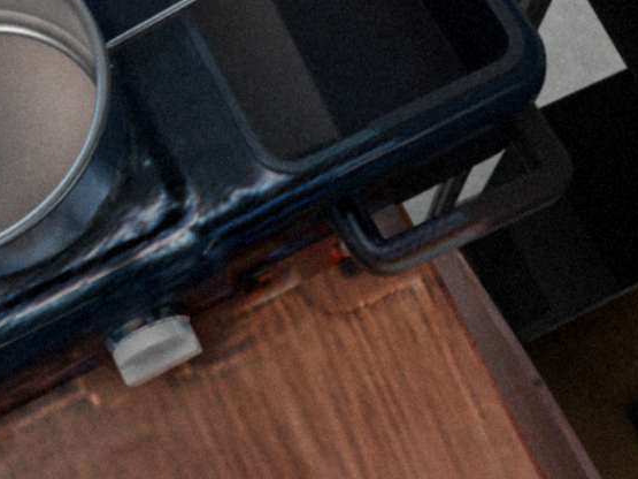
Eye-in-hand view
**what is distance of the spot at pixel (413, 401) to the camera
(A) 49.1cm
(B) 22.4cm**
(B) 22.4cm

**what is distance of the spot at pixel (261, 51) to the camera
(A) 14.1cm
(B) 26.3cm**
(B) 26.3cm

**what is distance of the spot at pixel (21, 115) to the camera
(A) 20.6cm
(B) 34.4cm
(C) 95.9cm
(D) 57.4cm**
(A) 20.6cm

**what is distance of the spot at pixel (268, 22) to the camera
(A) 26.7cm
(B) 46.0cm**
(A) 26.7cm

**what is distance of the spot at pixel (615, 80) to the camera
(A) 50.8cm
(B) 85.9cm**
(A) 50.8cm

